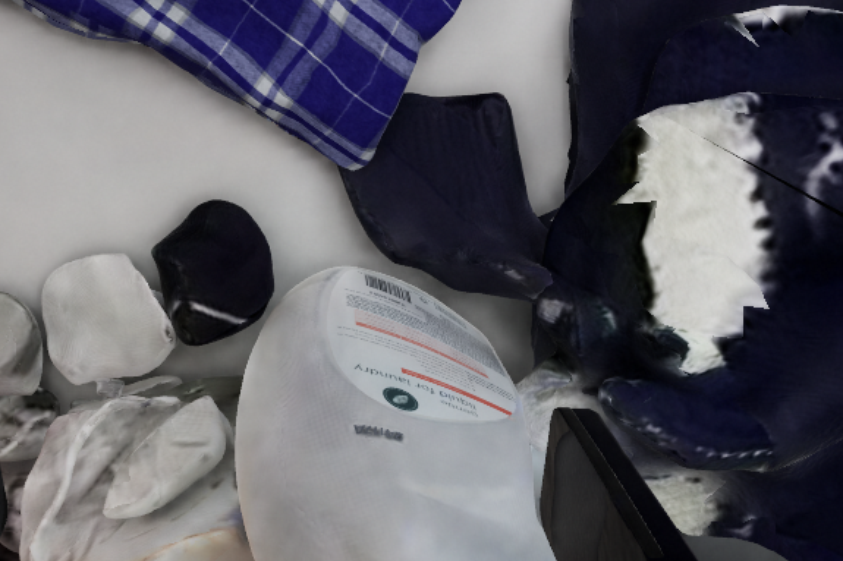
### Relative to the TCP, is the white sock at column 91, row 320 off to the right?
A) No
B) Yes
A

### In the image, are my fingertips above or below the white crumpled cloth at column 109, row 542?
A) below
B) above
B

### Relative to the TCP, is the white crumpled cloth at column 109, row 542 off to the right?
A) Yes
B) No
B

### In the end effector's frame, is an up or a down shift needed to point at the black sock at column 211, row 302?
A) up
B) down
B

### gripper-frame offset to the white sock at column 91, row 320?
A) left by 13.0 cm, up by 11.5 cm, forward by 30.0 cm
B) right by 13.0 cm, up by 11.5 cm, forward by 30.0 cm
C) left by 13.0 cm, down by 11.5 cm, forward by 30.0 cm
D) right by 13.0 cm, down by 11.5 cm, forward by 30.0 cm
C

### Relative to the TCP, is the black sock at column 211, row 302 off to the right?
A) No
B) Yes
A

